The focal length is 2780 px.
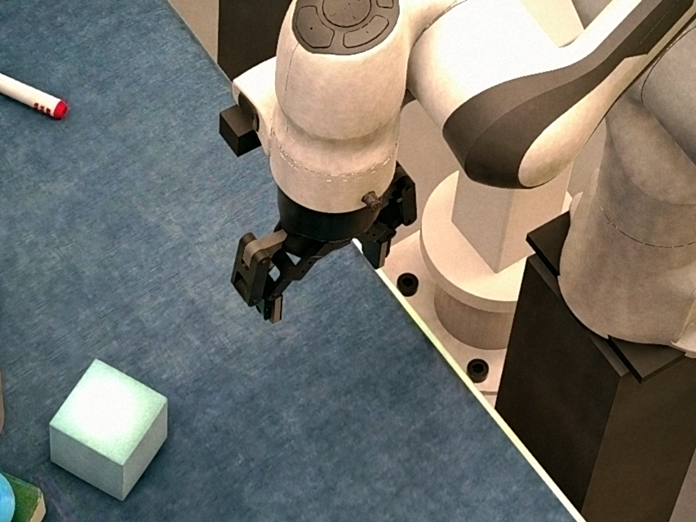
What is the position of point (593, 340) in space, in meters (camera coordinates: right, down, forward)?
(0.213, 0.069, 2.408)

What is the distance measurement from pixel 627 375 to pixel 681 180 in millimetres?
245

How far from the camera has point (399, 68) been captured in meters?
1.822

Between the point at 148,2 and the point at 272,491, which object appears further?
the point at 148,2

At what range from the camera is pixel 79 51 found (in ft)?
8.300

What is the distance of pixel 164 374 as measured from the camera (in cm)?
236.5

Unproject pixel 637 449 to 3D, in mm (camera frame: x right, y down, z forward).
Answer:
(268, 174, 2575)

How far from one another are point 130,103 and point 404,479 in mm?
444

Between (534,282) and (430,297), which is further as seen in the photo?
(430,297)

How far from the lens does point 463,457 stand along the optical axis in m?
2.341

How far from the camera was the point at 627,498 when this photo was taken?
2676 mm

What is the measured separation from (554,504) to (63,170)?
1.739ft

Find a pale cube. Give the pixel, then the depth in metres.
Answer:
[134,429], 2.259 metres

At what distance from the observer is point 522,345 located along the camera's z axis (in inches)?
100.46

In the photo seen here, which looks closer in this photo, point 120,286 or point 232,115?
point 232,115

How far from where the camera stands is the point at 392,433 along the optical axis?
234.8 cm

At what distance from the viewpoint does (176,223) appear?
244.2cm

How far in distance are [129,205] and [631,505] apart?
60.5cm
